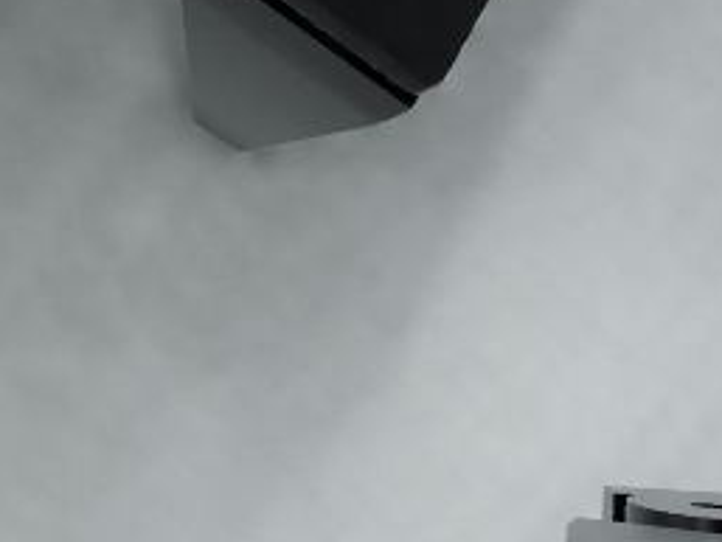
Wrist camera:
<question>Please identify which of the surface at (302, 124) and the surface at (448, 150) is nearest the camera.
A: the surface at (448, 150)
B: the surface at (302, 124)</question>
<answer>B</answer>
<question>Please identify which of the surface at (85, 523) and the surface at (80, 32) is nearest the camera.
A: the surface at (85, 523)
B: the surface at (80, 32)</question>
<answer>B</answer>
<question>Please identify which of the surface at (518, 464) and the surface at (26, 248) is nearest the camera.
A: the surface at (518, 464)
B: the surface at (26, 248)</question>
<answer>B</answer>
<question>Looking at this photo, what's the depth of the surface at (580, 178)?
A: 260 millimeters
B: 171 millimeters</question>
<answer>A</answer>
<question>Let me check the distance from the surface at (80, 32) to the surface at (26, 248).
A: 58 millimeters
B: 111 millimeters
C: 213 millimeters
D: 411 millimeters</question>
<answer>A</answer>
